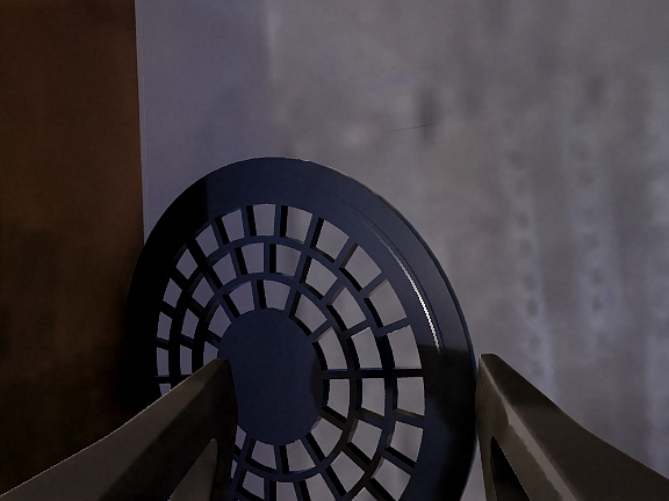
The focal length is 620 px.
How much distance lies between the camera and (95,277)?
0.513 feet

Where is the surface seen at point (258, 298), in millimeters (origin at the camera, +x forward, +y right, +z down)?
(142, -17, 11)

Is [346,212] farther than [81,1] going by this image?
No

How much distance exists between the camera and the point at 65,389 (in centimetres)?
14.6

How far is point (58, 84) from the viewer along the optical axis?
14.4 cm

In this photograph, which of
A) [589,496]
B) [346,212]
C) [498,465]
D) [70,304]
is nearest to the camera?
[589,496]

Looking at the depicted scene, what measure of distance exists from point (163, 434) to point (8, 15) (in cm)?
9.9

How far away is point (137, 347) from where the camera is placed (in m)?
0.17

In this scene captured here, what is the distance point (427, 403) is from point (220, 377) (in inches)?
1.60

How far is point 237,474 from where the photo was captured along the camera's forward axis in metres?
0.15

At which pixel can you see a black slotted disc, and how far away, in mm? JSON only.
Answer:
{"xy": [275, 377], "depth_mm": 140}

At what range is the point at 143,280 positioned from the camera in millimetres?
163

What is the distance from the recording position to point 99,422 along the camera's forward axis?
15.7 cm

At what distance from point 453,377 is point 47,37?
0.379 feet

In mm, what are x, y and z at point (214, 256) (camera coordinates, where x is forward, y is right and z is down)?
(149, -29, 2)

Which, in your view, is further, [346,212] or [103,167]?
[103,167]

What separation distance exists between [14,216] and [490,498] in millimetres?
109

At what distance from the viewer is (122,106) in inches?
6.58
